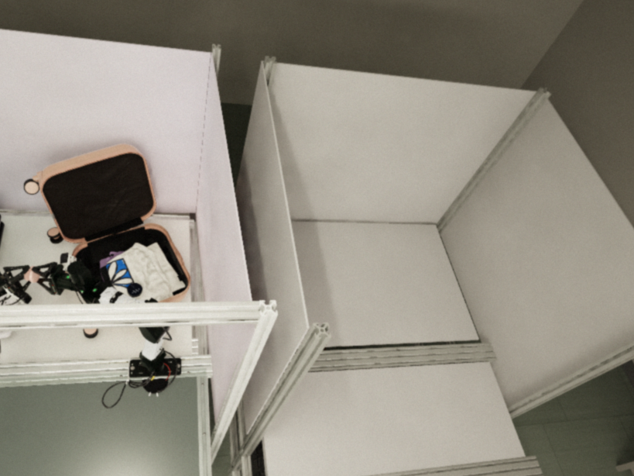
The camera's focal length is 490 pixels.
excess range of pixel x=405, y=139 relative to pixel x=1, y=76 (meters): 0.60
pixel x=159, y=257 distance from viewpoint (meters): 2.15
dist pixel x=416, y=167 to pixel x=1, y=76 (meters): 1.78
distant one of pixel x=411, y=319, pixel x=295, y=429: pixel x=411, y=319
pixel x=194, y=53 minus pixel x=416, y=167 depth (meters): -0.71
